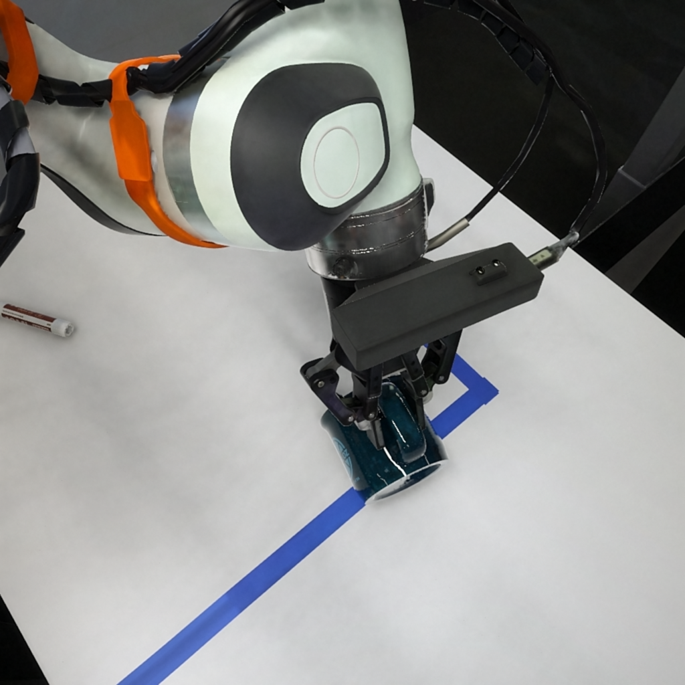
Find the depth of the spot at [340, 203]. Reply in plain English.
Along the camera's viewing axis, the spot at [340, 203] is 11.5 inches out.

Straight-line distance, the spot at [376, 216] to the spot at [37, 35]? Reply in plain English.
The estimated distance from the spot at [37, 35] to the spot at [376, 216] is 7.8 inches.

I'm wondering how far the spot at [340, 203] is from the spot at [93, 332]. Reply in plain English.
A string stretched from the spot at [93, 332] to the spot at [340, 203] would measure 19.4 inches.

From where this photo was taken, how far away is the spot at [37, 35]? Reply in plain English.
From where the picture was taken, the spot at [37, 35] is about 11.0 inches away.

What distance separates the spot at [219, 108] from the camera? Reply in plain English.
The photo places the spot at [219, 108] at a depth of 10.2 inches.

